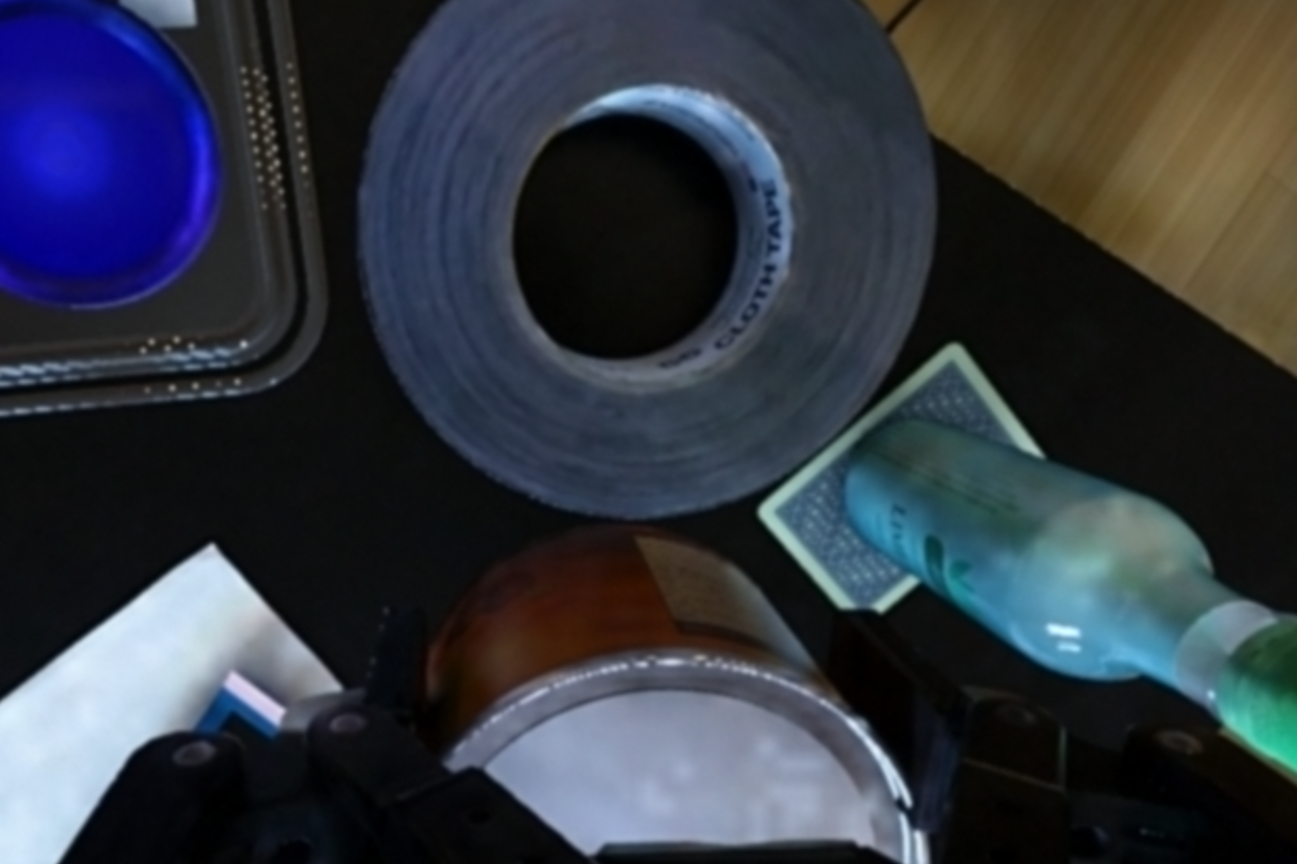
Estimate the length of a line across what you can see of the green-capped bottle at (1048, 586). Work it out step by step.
Actual size ≈ 4.5 cm
Opposite edges: (1010, 644), (1115, 485)
Apparent size = √((1115 - 1010)² + (644 - 485)²) = 191 px
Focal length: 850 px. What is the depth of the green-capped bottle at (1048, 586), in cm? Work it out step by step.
Distance from the camera = focal length · actual size / apparent size = 850 · 4.5 / 191 = 20.0 cm
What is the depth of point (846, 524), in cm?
30.2
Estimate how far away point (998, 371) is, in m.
0.294
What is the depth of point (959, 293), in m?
0.286
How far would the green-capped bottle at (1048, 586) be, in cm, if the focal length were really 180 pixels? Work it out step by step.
Distance from the camera = focal length · actual size / apparent size = 180 · 4.5 / 191 = 4.2 cm
